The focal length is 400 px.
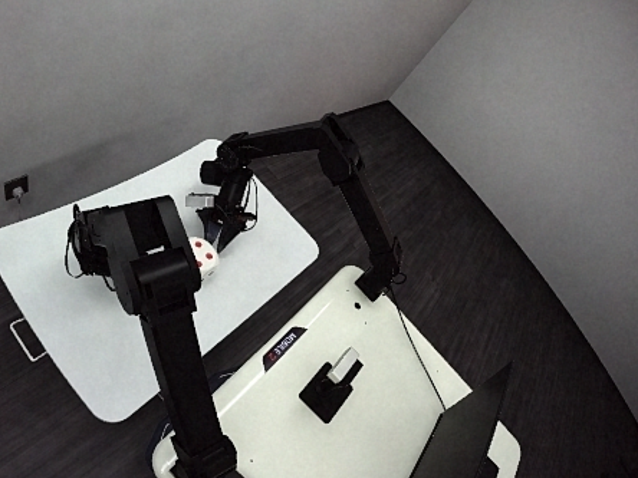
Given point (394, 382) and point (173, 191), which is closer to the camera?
point (394, 382)

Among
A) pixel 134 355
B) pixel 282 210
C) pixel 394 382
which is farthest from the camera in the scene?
pixel 282 210

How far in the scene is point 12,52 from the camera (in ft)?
2.108

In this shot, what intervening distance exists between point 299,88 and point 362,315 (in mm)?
1463

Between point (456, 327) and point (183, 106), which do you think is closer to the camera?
point (183, 106)

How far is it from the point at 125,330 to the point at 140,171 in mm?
1020

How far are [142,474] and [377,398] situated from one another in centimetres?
85.3

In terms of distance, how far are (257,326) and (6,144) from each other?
1.171 metres

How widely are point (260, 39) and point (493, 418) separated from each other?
4.665 ft

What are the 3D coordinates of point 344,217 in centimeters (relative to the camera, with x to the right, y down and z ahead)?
(14.6, -12.5, 231.0)

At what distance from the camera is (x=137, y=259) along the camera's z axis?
0.379m

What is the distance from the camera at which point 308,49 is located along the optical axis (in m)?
1.706

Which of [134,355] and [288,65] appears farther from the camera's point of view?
[288,65]

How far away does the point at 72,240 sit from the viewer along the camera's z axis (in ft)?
2.003

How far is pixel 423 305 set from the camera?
2267 millimetres

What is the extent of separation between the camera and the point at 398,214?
2635 millimetres

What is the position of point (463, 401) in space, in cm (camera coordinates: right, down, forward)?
(32.8, 36.5, 81.2)

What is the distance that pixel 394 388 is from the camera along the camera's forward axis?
2.831 feet

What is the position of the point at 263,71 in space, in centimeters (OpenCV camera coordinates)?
(-23.2, -72.1, 159.8)

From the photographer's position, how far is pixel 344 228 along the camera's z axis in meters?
2.254

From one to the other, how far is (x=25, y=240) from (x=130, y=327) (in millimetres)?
291

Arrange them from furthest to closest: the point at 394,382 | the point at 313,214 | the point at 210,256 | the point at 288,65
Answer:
the point at 313,214 > the point at 288,65 > the point at 394,382 > the point at 210,256

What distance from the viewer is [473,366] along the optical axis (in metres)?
2.217
